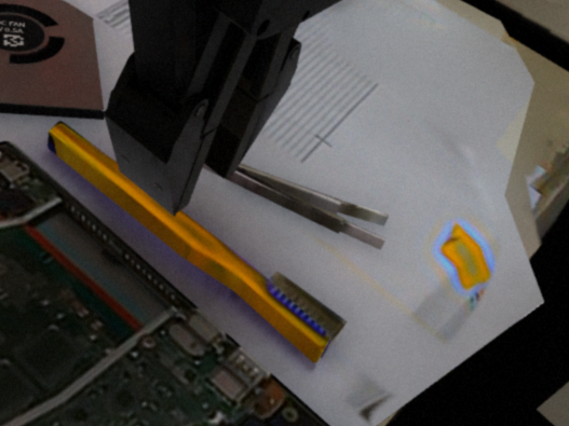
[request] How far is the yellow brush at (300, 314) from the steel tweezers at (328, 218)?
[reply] Around 6.2 centimeters.
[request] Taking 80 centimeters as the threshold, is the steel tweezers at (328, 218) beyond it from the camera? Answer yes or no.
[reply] No.
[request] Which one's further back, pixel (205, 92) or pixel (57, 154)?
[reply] Pixel (57, 154).
